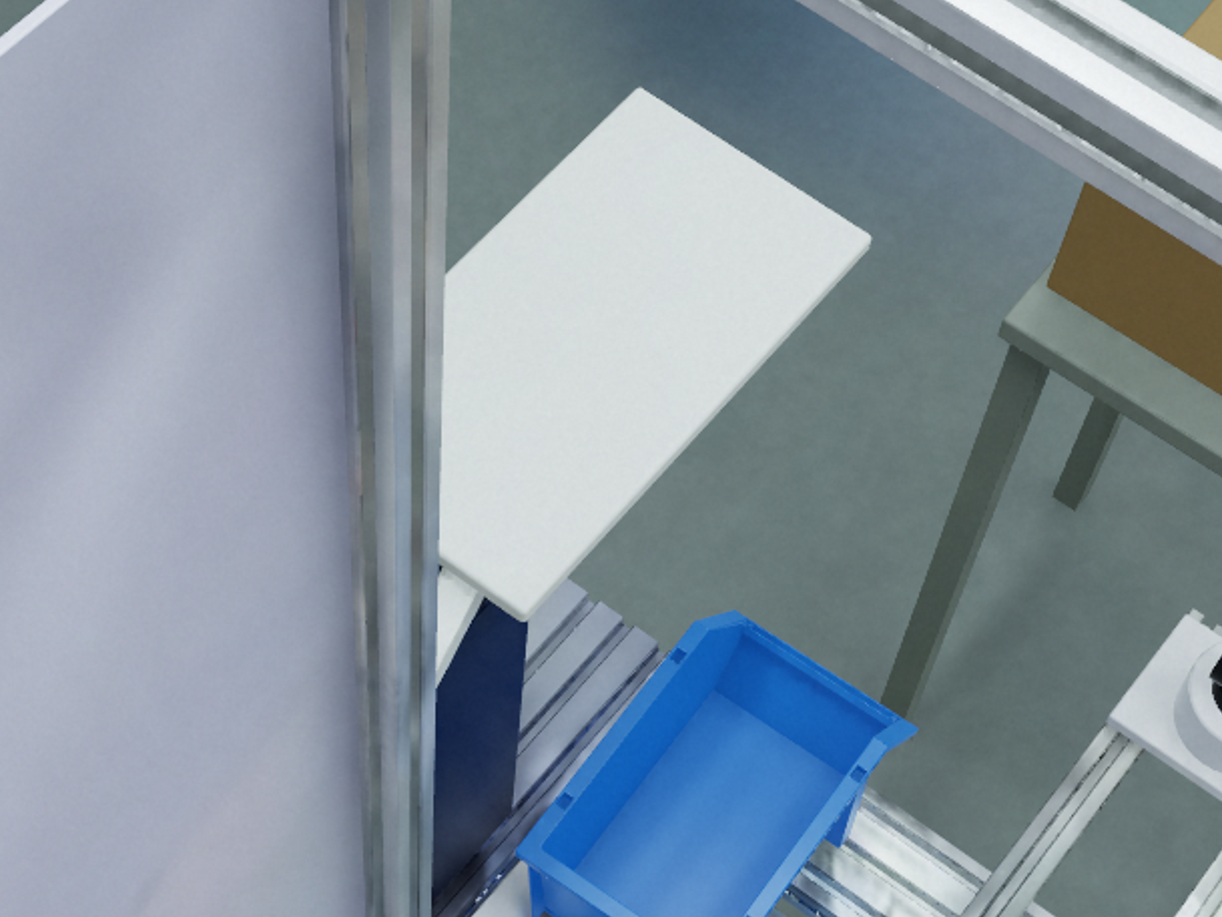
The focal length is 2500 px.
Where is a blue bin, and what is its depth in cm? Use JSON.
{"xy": [697, 823], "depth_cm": 161.5}
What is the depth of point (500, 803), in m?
1.575
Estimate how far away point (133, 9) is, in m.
0.676
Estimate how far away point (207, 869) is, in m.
1.140
